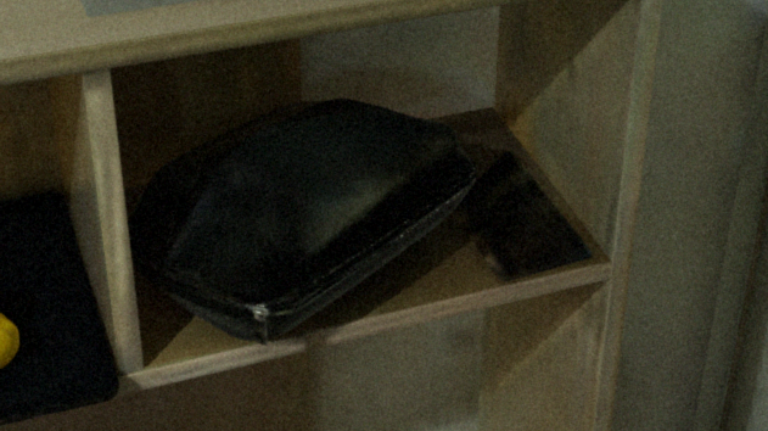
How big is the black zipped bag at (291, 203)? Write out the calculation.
True span ≈ 23.4 cm
Edge pixels: (163, 290), (417, 118)
Span in pixels = √((417 - 163)² + (290 - 118)²) = 307 px
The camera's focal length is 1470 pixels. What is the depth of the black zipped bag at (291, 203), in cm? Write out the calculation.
Depth = focal length · true span / span in pixels = 1470 · 23.4 / 307 = 112.0 cm
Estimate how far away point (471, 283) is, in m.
1.161
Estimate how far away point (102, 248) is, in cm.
100.4
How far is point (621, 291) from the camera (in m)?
1.211
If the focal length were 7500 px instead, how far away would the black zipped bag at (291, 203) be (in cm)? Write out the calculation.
Depth = focal length · true span / span in pixels = 7500 · 23.4 / 307 = 571.7 cm
